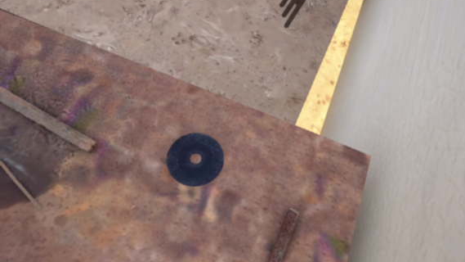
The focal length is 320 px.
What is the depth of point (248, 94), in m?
1.693
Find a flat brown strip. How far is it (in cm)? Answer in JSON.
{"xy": [21, 106], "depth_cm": 61.9}
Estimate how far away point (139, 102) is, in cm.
67.1
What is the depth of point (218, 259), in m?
0.571
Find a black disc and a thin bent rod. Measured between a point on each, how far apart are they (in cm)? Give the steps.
Black disc: pixel (193, 140), depth ≈ 65.2 cm
Thin bent rod: pixel (2, 164), depth ≈ 57.9 cm
Gap in the image plane ≈ 33.3 cm
Depth gap = 65.2 - 57.9 = 7.3 cm
Distance = sqrt(gap in the image plane^2 + depth gap^2) = sqrt(33.3^2 + 7.3^2) = 34.1 cm
